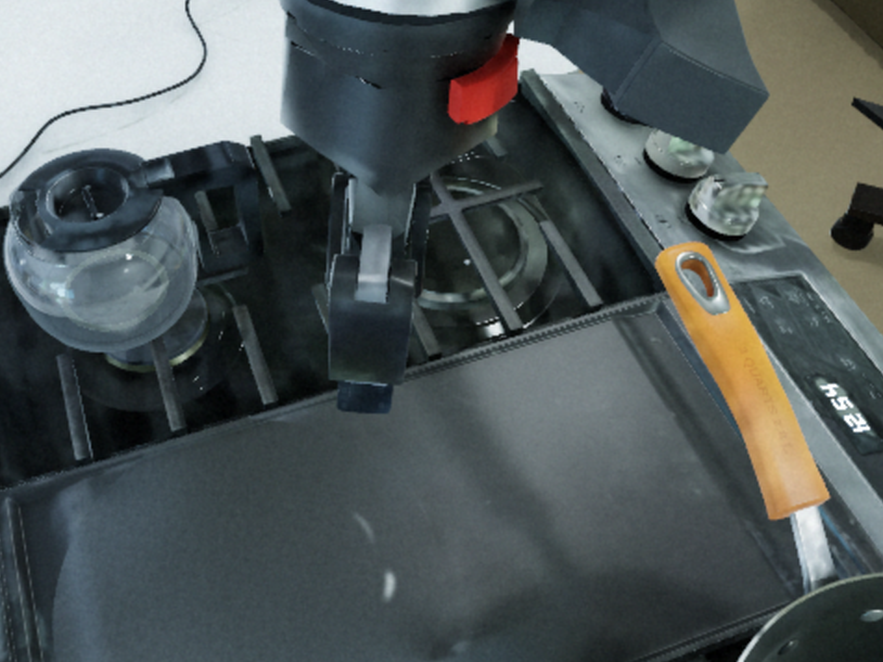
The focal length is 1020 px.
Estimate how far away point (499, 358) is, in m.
0.679
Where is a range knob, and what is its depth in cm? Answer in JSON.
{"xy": [731, 203], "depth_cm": 77.4}
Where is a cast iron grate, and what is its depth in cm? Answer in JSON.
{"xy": [650, 247], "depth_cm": 73.4}
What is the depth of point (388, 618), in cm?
57.0
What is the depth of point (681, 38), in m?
0.275
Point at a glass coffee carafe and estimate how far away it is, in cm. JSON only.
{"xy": [106, 284], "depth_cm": 62.4}
